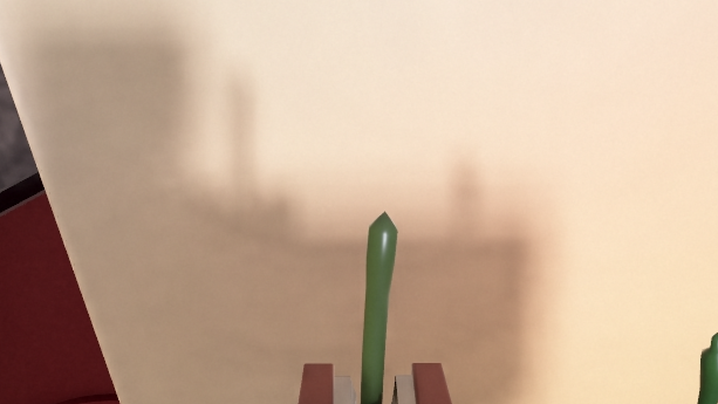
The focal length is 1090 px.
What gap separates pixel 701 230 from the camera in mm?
215

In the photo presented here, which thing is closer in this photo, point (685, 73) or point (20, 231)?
point (685, 73)

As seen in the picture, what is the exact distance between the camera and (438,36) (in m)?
0.198

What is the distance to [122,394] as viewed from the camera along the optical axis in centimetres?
22.7

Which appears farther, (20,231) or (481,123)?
(20,231)

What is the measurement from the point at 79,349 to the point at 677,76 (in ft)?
2.359

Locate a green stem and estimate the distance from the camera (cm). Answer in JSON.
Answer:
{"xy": [378, 258], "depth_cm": 11.7}

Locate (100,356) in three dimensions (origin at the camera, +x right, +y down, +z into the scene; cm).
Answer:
(-20.5, 12.2, 85.3)

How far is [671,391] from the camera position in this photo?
23.0 centimetres

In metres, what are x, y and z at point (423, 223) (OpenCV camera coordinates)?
(0.013, 0.004, 0.213)

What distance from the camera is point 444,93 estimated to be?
202 mm

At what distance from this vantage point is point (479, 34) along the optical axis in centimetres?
19.8

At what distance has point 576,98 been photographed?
204 millimetres

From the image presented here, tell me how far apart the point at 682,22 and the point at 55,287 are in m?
0.700

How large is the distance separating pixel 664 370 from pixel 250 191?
0.310 feet

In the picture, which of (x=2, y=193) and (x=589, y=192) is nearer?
(x=589, y=192)

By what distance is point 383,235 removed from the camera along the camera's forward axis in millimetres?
116

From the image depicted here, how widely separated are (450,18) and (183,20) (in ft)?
0.156
